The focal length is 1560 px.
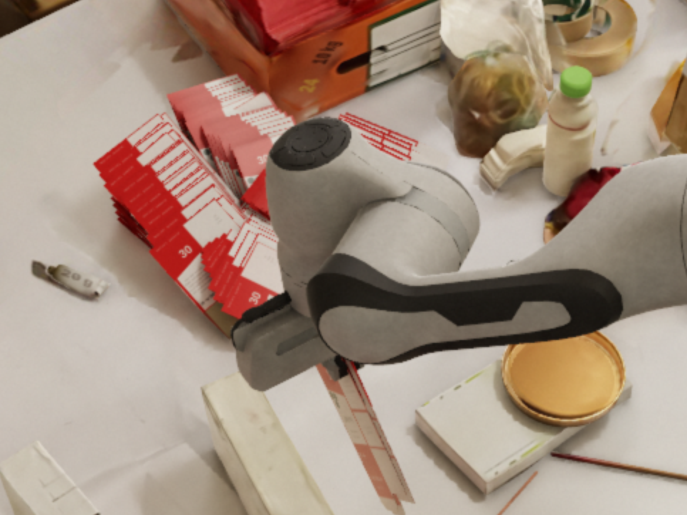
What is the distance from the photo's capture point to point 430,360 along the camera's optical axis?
1.93 metres

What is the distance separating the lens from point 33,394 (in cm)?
192.0

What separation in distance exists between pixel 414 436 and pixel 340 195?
2.106 ft

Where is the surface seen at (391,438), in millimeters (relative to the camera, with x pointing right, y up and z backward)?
(57, -215, -1856)

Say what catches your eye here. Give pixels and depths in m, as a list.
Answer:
- orange box (336, 78): 2.170 m
- white bottle (561, 162): 2.034 m
- tape roll (571, 30): 2.186 m

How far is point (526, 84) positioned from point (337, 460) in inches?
23.35

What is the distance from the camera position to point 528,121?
2.10m

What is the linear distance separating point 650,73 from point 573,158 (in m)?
0.28

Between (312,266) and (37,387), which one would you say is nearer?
(312,266)

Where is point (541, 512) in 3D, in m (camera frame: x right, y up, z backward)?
(0.225, -0.290, -1.784)

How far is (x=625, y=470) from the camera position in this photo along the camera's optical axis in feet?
5.95

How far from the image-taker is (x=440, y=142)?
2161 millimetres

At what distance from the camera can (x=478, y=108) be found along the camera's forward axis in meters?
2.12

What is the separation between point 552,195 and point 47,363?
2.291ft

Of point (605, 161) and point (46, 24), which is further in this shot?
point (46, 24)

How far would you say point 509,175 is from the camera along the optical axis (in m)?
2.11

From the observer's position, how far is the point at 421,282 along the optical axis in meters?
1.20
